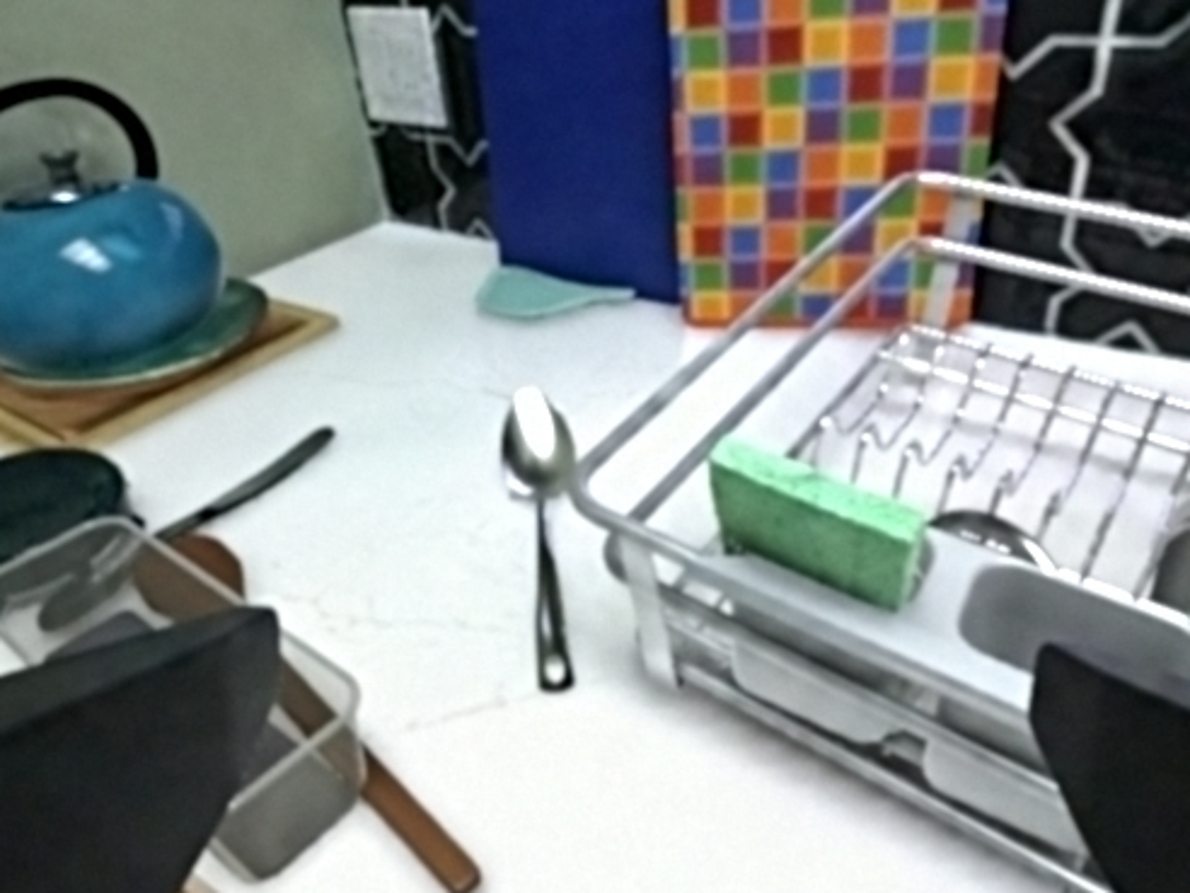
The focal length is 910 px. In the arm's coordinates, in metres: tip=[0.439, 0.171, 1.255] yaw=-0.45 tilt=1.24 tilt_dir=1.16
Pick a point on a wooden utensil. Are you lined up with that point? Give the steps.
Wooden utensil: pixel (438, 845)
Where the gripper would land, going straight down: below the image
Gap right in the image ≈ -0.091 m
Gap up in the image ≈ 0.146 m
Image right, in the arm's axes = (cos(yaw), sin(yaw)) = (cos(-0.45), sin(-0.45)) = (0.900, -0.435)
Image up, in the arm's axes = (-sin(yaw), cos(yaw)) = (0.435, 0.900)
Move = gap right · image right + gap up · image up = -0.091 · (0.900, -0.435) + 0.146 · (0.435, 0.900) = (-0.018, 0.171) m
New position = tip + move = (0.439, 0.171) + (-0.018, 0.171) = (0.421, 0.342) m
Distance to move = √((-0.018)² + 0.171²) = 0.172 m
Lined up (within 0.02 m)? 0.172 ≥ 0.02, so no
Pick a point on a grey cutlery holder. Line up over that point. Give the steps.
Grey cutlery holder: pixel (990, 644)
Where the gripper would land, going straight down: below the image
Gap right in the image ≈ 0.123 m
Gap up in the image ≈ 0.180 m
Image right, in the arm's axes = (cos(yaw), sin(yaw)) = (cos(-0.45), sin(-0.45)) = (0.900, -0.435)
Image up, in the arm's axes = (-sin(yaw), cos(yaw)) = (0.435, 0.900)
Move = gap right · image right + gap up · image up = 0.123 · (0.900, -0.435) + 0.180 · (0.435, 0.900) = (0.189, 0.108) m
New position = tip + move = (0.439, 0.171) + (0.189, 0.108) = (0.628, 0.279) m
Distance to move = √(0.189² + 0.108²) = 0.218 m
Lined up before the move (within 0.02 m)? 0.218 ≥ 0.02, so no
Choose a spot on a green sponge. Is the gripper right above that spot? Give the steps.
Green sponge: pixel (789, 516)
Where the gripper would land, going straight down: below the image
Gap right in the image ≈ 0.042 m
Gap up in the image ≈ 0.158 m
Image right, in the arm's axes = (cos(yaw), sin(yaw)) = (cos(-0.45), sin(-0.45)) = (0.900, -0.435)
Image up, in the arm's axes = (-sin(yaw), cos(yaw)) = (0.435, 0.900)
Move = gap right · image right + gap up · image up = 0.042 · (0.900, -0.435) + 0.158 · (0.435, 0.900) = (0.107, 0.124) m
New position = tip + move = (0.439, 0.171) + (0.107, 0.124) = (0.546, 0.295) m
Distance to move = √(0.107² + 0.124²) = 0.164 m
Lined up (within 0.02 m)? 0.164 ≥ 0.02, so no
